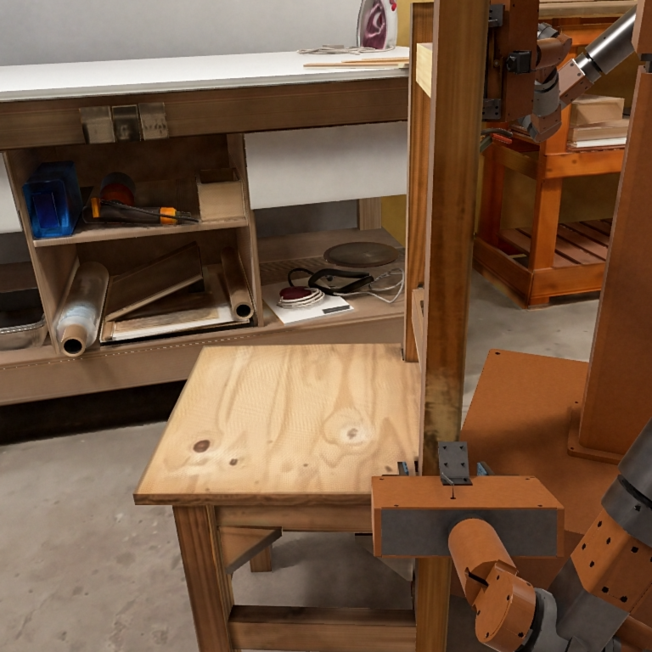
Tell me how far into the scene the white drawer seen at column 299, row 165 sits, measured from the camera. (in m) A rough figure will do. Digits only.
1.5
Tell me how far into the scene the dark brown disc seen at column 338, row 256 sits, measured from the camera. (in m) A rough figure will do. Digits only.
2.1
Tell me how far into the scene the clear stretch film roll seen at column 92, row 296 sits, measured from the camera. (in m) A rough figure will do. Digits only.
1.7
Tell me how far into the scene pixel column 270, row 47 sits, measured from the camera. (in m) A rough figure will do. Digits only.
2.3
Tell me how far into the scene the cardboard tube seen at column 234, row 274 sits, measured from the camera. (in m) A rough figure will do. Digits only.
1.8
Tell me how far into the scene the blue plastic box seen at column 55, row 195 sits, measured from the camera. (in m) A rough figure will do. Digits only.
1.4
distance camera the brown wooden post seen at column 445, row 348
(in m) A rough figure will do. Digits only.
0.7
